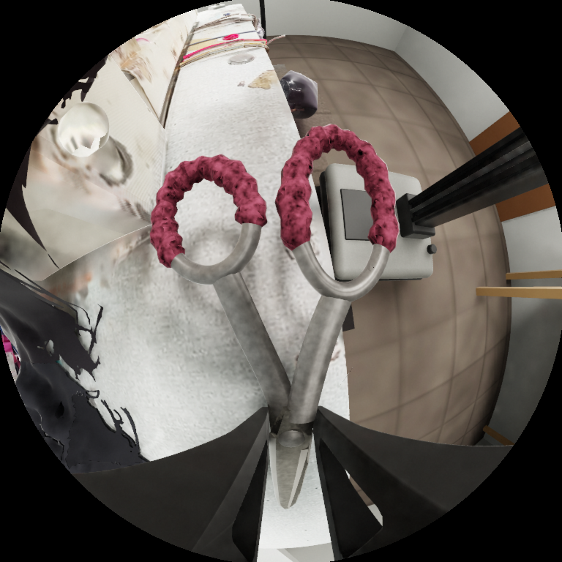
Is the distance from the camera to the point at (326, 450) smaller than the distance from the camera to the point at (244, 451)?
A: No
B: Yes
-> A
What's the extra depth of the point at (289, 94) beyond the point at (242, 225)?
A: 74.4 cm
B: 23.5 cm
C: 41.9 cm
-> C
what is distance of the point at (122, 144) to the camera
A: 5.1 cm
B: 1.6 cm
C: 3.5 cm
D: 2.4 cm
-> A
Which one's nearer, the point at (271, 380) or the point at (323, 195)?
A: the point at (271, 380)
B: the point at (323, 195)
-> A
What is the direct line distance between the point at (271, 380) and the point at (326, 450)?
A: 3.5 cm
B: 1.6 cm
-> A
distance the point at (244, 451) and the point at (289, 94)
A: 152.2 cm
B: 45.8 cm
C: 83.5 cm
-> C
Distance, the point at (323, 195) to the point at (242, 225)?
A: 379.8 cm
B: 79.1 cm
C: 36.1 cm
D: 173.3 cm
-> B
